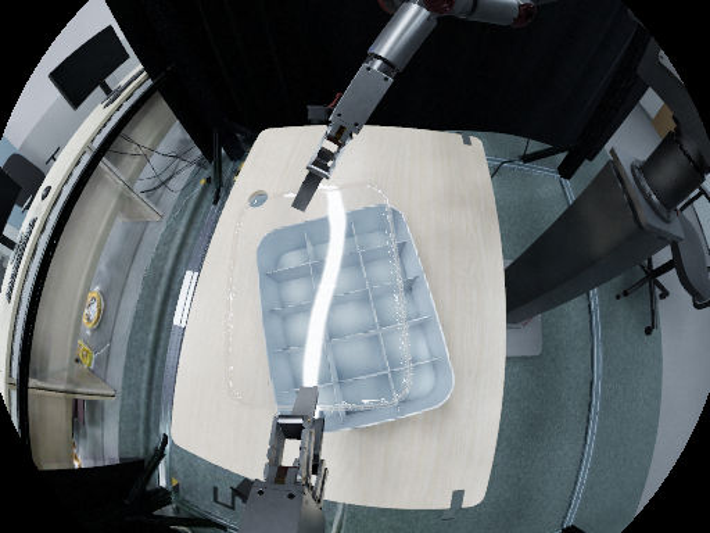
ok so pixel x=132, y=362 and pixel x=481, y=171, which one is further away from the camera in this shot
Pixel x=132, y=362.
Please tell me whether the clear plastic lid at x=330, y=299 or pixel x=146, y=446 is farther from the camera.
Pixel x=146, y=446.
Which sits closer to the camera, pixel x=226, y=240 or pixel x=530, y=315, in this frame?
Pixel x=226, y=240.
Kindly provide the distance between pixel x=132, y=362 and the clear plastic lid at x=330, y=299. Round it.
1.47 m.
